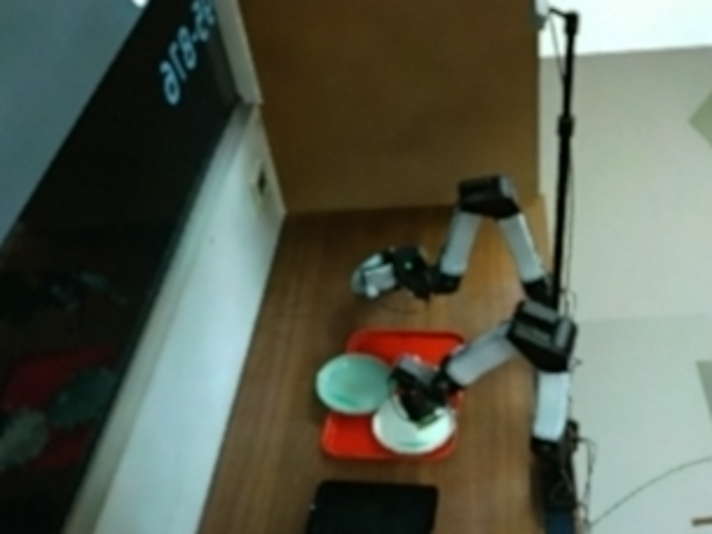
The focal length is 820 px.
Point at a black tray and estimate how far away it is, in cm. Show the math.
Location: (352, 528)
Edges: (306, 519), (435, 527)
Span in the image = sqrt((435 - 306)**2 + (527 - 519)**2) = 129 px
True span ~ 26.7 cm
Distance = focal length * true span / span in the image = 820 * 26.7 / 129 = 169.7 cm
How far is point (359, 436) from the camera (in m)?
1.878
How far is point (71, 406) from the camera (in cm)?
133.1
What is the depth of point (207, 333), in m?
1.841
